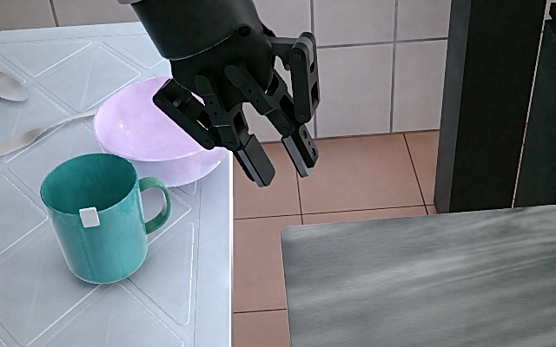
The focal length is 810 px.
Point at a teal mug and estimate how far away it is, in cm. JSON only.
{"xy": [82, 222], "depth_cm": 68.1}
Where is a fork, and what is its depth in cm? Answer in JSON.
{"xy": [19, 144], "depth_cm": 92.3}
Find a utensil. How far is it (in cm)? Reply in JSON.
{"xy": [10, 85], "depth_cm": 101.6}
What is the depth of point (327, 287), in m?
0.735
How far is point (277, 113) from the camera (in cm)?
57.6
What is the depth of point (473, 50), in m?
1.547
